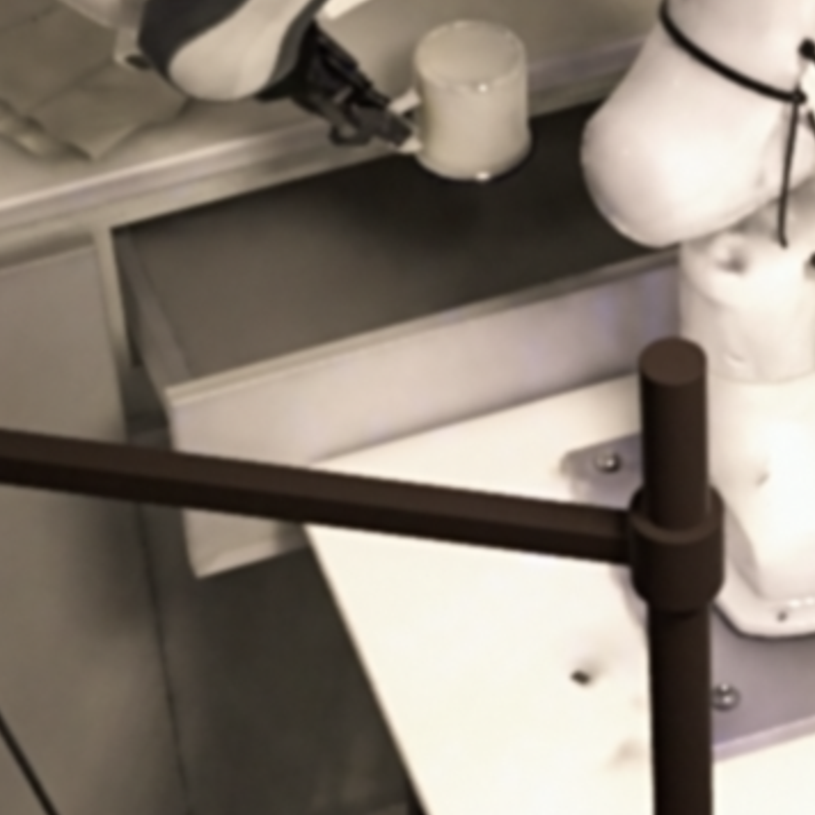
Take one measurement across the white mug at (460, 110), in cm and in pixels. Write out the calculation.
True size: about 11.6 cm
Edge pixels: (460, 20), (460, 184)
Size in the image = 184 - 20 = 164 px
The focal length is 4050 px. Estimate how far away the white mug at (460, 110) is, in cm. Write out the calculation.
Depth = focal length * true size / size in the image = 4050 * 11.6 / 164 = 286.5 cm
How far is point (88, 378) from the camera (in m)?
3.02
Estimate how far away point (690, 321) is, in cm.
270.0
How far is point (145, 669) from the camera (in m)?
3.26
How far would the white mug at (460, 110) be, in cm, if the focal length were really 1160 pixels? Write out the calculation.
Depth = focal length * true size / size in the image = 1160 * 11.6 / 164 = 82.0 cm
